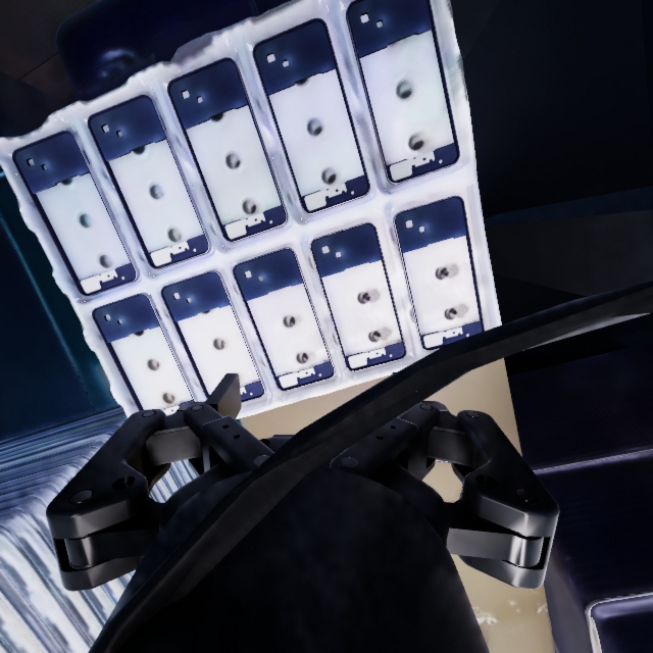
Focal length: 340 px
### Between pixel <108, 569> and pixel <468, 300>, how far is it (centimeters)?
38.6 cm.

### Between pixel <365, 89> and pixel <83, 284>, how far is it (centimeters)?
37.4 cm.

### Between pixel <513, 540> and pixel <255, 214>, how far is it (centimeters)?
35.7 cm.

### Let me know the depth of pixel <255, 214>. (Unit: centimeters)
37.2 cm.

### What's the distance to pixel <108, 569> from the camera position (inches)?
3.8 in.

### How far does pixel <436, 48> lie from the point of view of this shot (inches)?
12.6 in.

